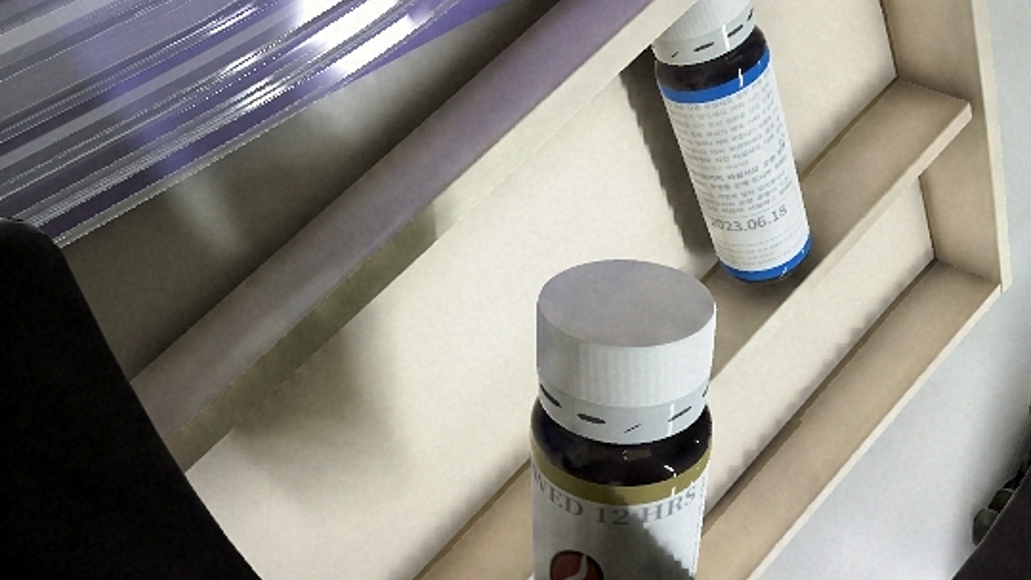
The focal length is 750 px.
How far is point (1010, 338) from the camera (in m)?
0.366
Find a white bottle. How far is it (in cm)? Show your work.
Location: (739, 149)
Edges: (691, 178), (790, 144)
Size in pixels = √((790 - 691)² + (178 - 144)²) = 105 px
Real size ≈ 2.3 cm
Depth = focal length × real size / size in pixels = 750 × 2.3 / 105 = 16.4 cm
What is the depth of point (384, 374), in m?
0.157
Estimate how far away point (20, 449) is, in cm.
2.0
